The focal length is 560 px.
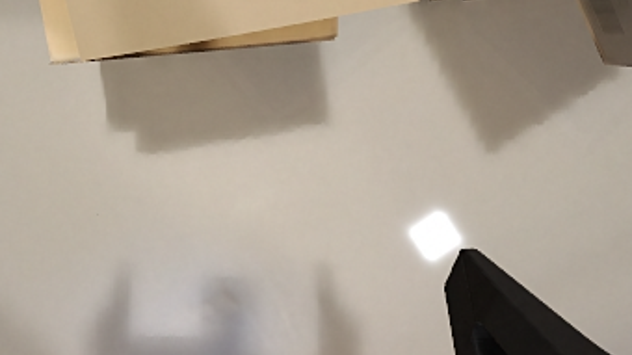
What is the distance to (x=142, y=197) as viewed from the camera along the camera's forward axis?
302 mm

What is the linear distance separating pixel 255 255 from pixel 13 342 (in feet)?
0.51

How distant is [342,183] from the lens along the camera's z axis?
1.069ft

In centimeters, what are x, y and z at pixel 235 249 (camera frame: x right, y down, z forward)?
(-5.0, 4.3, 32.3)

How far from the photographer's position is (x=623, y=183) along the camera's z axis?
36.4 cm

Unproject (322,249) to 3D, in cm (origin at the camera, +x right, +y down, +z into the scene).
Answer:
(0.1, 4.3, 33.4)

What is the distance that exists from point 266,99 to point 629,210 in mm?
230

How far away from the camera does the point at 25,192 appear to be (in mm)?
287

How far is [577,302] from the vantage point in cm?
38.1

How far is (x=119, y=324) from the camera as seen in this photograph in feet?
1.05

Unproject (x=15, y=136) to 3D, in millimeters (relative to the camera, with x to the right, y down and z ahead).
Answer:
(-162, -22, 278)

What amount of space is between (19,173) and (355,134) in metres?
0.19

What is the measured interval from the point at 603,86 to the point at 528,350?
285mm

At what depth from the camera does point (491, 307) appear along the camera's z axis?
0.355ft

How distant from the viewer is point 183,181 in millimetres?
305

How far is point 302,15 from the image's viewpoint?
0.16 meters
